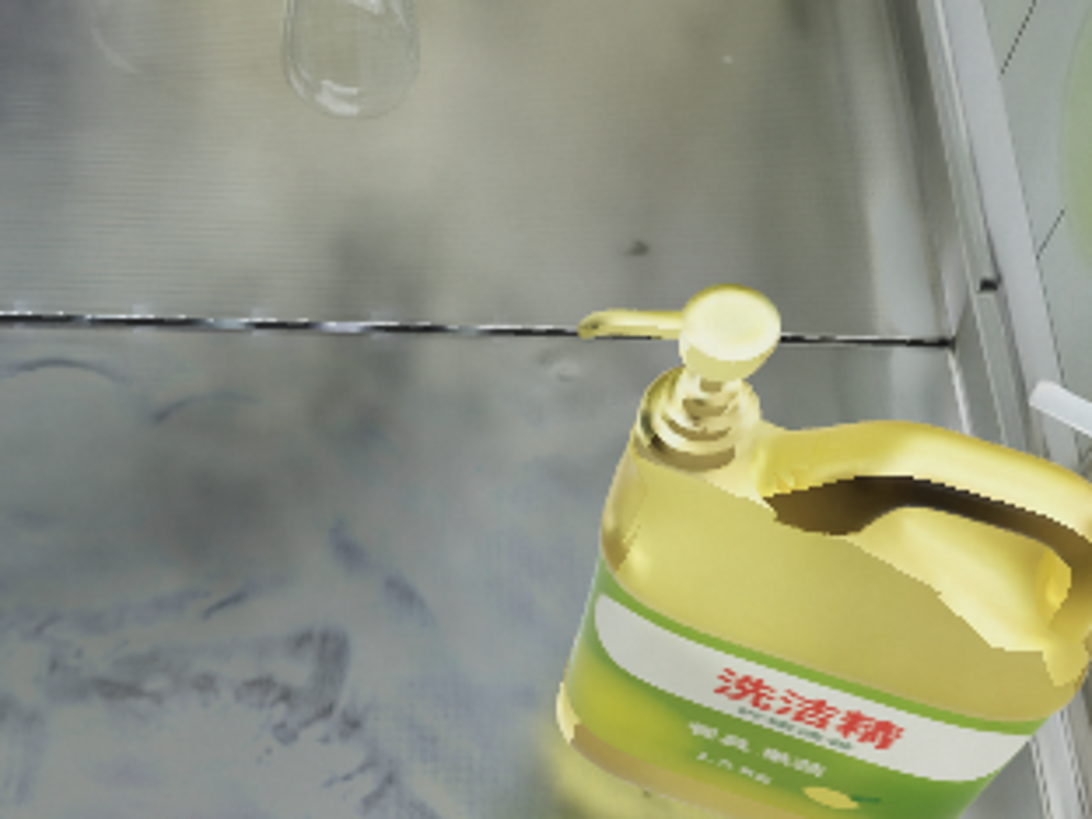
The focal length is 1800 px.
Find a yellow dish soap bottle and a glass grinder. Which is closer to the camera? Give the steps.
Yellow dish soap bottle: at (761, 607), depth ≈ 53.8 cm
Glass grinder: at (362, 1), depth ≈ 76.6 cm
Compare the depths: 53.8 < 76.6
Closer: yellow dish soap bottle
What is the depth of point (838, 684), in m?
0.55
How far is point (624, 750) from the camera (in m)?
0.64
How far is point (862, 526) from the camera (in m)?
0.53
